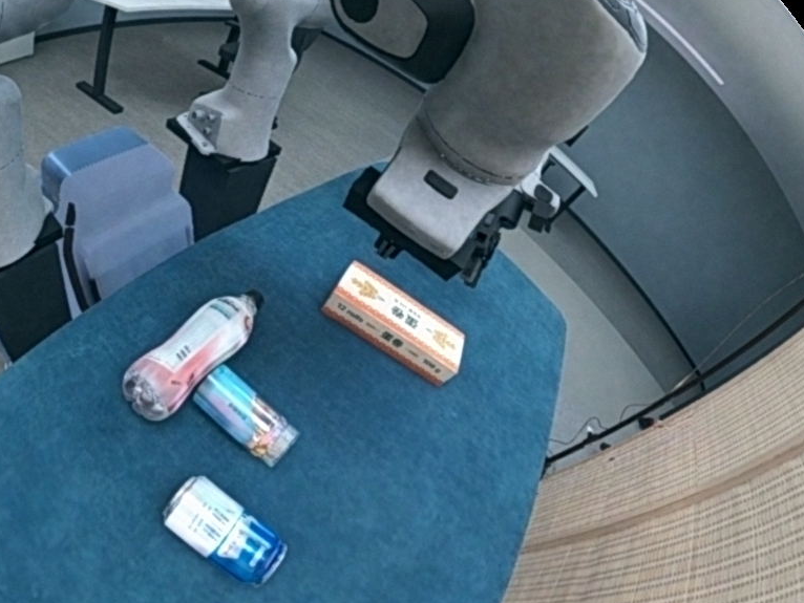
The clear plastic jar @ x=232, y=397 width (centimeters)? Leave out the unit. 5
Tell me which of the plastic bottle @ x=207, y=328 and the orange snack box @ x=397, y=311 is more distant from the lens. orange snack box
Could you estimate how far the clear plastic jar @ x=232, y=397 is from the camera (centimeters)? Leave out the unit. 40
Which is of larger size, the clear plastic jar @ x=232, y=397 or the orange snack box @ x=397, y=311? orange snack box
What's the straight distance from the plastic bottle @ x=207, y=328 over to the orange snack box @ x=397, y=311 (centimeters)? Leave out the unit. 29
